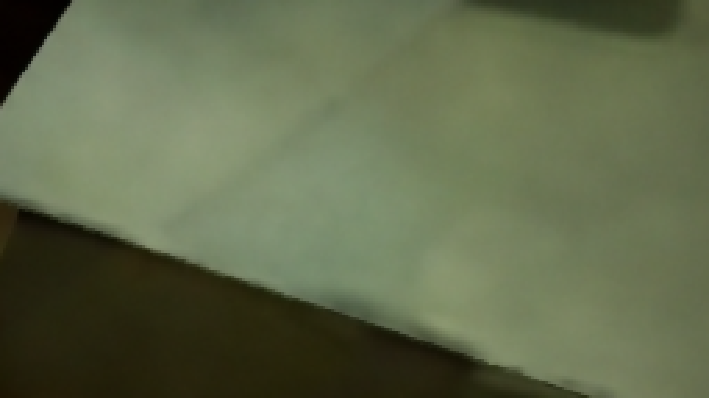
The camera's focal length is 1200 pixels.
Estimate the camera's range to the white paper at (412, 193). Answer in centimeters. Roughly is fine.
Around 40 centimeters
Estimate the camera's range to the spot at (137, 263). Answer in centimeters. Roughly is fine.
Around 39 centimeters
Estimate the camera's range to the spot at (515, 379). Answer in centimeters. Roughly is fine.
Around 36 centimeters
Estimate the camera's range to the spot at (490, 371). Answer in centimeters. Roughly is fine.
Around 36 centimeters
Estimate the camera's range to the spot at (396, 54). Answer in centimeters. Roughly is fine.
Around 43 centimeters
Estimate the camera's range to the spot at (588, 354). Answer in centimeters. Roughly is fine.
Around 36 centimeters
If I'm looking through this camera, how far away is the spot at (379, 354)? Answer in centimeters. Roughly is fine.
Around 37 centimeters
